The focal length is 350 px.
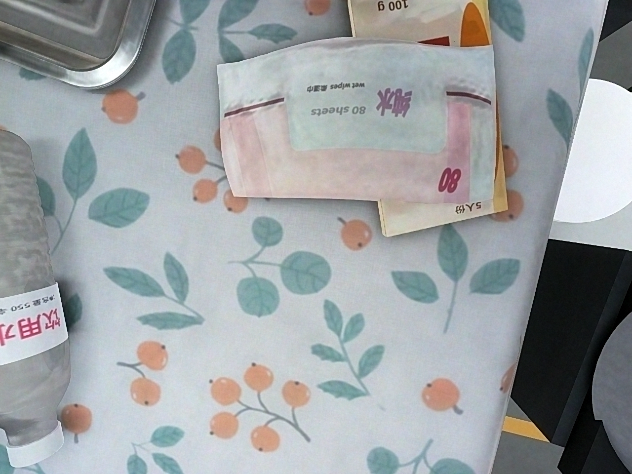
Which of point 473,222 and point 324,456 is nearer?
point 473,222

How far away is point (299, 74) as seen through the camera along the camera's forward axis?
0.678 ft

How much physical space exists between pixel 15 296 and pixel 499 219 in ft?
1.02

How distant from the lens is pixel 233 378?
0.26 metres

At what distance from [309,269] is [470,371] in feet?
0.42

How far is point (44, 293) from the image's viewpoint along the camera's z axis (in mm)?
233

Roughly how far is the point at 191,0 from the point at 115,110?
9.2 cm

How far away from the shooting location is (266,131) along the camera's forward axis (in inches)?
8.61

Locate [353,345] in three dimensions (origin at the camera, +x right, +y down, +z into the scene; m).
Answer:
(0.026, 0.076, 0.246)

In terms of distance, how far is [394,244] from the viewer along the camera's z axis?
239mm

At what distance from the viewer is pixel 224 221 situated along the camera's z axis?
0.25 meters

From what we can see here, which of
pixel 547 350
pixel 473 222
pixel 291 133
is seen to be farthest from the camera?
pixel 547 350

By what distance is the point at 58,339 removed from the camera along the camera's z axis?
9.45 inches

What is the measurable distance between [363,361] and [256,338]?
0.254 feet

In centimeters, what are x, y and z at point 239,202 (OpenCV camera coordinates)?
(-5.4, -2.4, 24.6)

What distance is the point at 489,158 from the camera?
204 mm

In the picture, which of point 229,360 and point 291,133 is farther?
point 229,360

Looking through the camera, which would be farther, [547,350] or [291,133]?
[547,350]

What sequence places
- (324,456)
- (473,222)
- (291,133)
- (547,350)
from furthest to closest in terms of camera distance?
(547,350)
(324,456)
(473,222)
(291,133)

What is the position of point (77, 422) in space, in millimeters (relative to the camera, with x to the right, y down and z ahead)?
(-182, 142, 270)

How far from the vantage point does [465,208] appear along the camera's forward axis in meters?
0.21

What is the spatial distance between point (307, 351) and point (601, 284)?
0.21 m

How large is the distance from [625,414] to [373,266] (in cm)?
16.7
